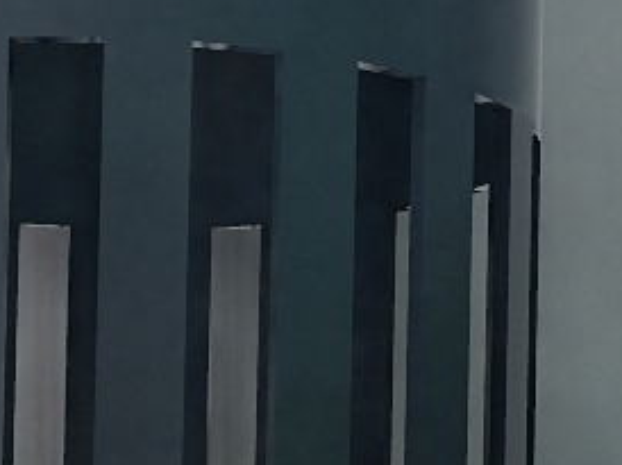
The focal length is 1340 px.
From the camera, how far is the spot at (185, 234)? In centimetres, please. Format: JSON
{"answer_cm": 7.6}

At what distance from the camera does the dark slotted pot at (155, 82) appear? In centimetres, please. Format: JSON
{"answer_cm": 7.6}

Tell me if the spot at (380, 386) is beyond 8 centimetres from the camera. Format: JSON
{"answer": true}

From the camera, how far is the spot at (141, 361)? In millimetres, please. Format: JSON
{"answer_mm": 74}

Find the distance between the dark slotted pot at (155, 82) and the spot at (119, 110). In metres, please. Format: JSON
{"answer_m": 0.003}

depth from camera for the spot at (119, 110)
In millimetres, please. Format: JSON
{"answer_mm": 76}

